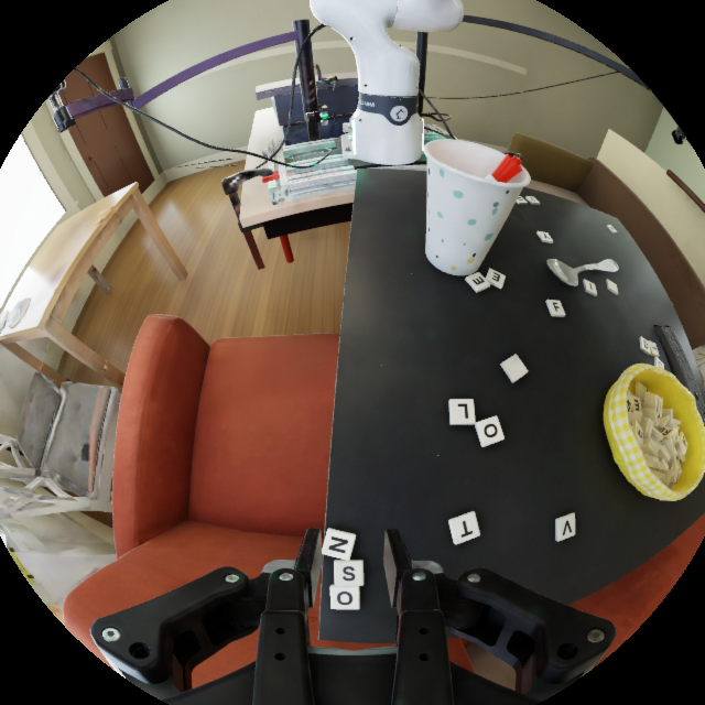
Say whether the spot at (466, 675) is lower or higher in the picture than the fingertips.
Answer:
Lower
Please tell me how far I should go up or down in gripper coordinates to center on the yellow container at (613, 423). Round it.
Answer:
Up 0.04 metres
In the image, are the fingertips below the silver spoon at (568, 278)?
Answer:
Yes
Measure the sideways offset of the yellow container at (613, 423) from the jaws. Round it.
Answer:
Right 0.21 metres
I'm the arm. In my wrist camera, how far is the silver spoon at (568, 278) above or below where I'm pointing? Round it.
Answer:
Up 0.20 metres
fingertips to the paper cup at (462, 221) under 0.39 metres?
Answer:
Yes
